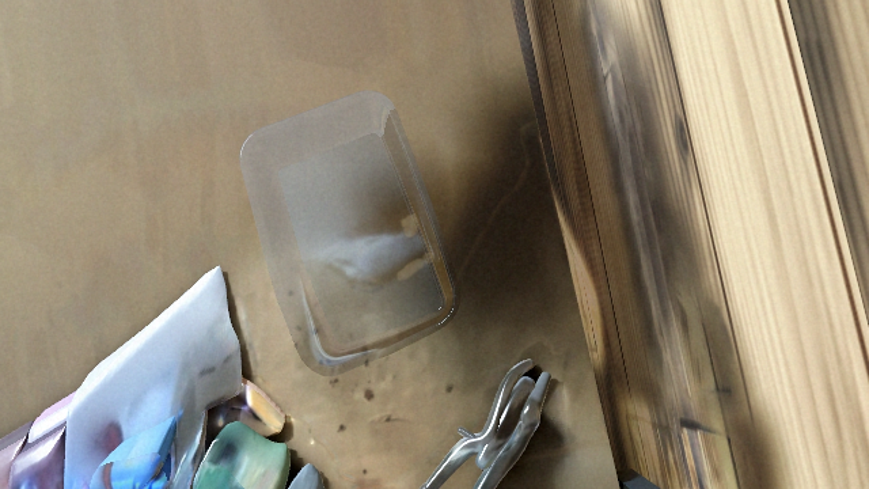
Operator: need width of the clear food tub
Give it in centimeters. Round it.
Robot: approx. 12cm
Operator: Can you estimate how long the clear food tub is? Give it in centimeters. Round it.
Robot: approx. 19cm
